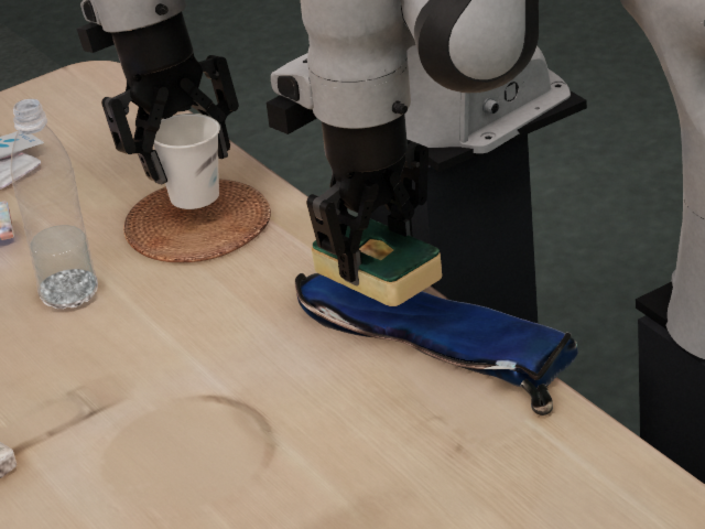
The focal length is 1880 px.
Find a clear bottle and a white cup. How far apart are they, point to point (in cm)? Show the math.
Clear bottle: at (34, 191), depth ≈ 180.6 cm
White cup: at (180, 159), depth ≈ 192.5 cm
Difference across the image ≈ 13.4 cm
Depth difference = 192.5 − 180.6 = 11.9 cm
Distance = √(difference across the image² + depth difference²) = √(13.4² + 11.9²) = 17.9 cm
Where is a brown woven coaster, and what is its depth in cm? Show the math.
Location: (191, 231)
Opposite edges: (123, 232), (270, 211)
Apparent size = √((270 − 123)² + (232 − 211)²) = 148 px
Actual size ≈ 15.7 cm
Depth = focal length × actual size ÷ apparent size = 1880 × 15.7 ÷ 148 = 199.4 cm
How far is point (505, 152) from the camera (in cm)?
210.3
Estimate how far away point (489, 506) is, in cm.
158.7
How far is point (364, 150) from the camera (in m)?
1.662
